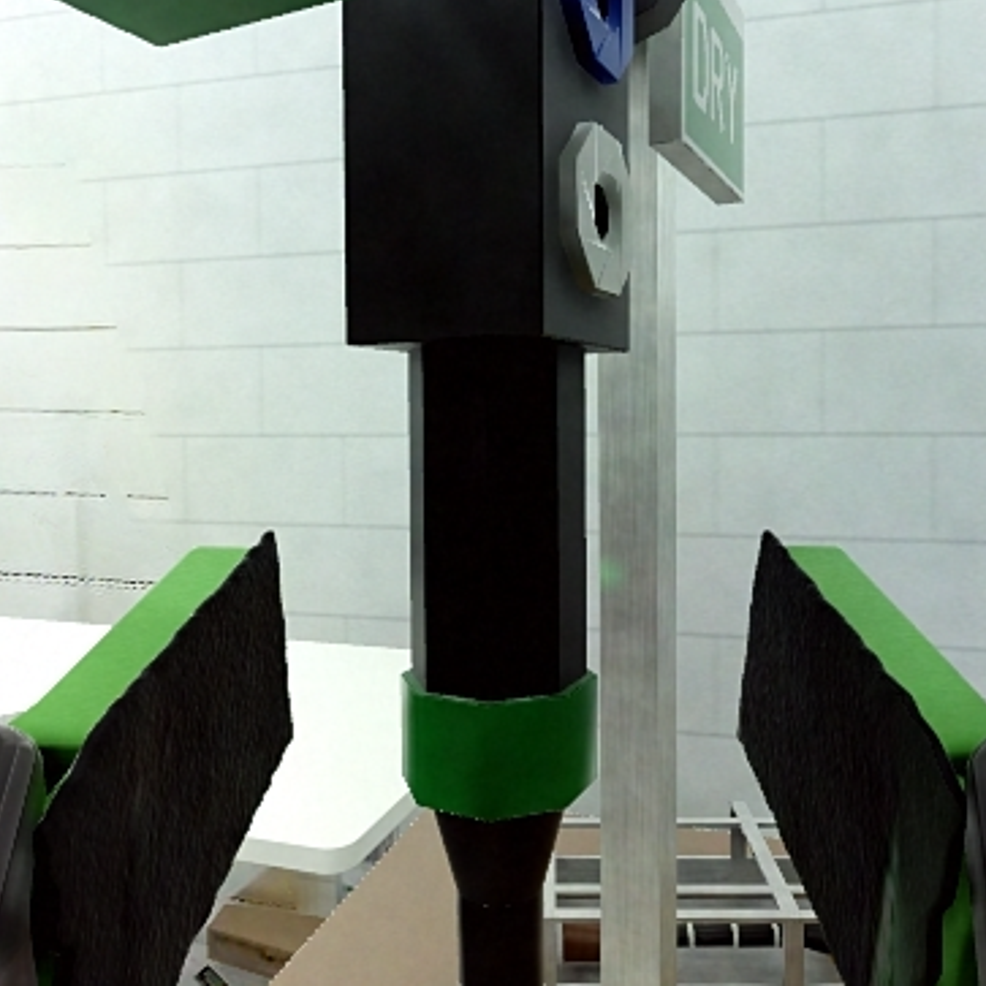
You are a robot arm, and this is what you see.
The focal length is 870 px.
For a straight-on approach to the spot at pixel [539, 207], shift the end effector 0.2 cm right and 4.8 cm up.
In the gripper's forward direction, the gap from the tips to the spot at pixel [539, 207] measures 1.6 cm.
The Euclidean distance from the gripper fingertips to the spot at pixel [628, 612] is 18.4 cm.
